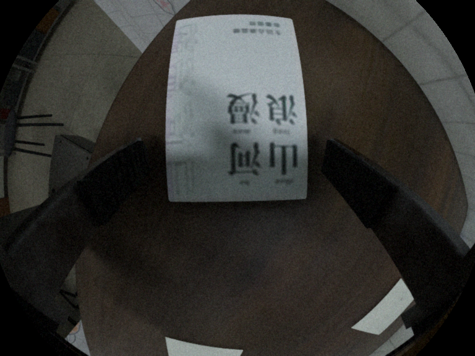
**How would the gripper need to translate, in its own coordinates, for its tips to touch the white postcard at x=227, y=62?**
0.2 inches to the left, then 2.0 inches up, then 1.7 inches forward

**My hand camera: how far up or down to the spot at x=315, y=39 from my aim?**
3.2 inches up

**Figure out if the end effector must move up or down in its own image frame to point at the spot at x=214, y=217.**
down

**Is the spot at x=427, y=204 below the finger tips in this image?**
yes

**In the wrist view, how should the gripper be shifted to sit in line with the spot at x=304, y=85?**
1.9 inches to the right, then 1.5 inches up

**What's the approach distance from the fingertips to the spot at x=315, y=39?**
2.2 inches

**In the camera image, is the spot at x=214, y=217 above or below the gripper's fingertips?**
below

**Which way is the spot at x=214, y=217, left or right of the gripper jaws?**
left

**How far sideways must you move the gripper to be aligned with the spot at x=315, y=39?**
2.5 inches to the right

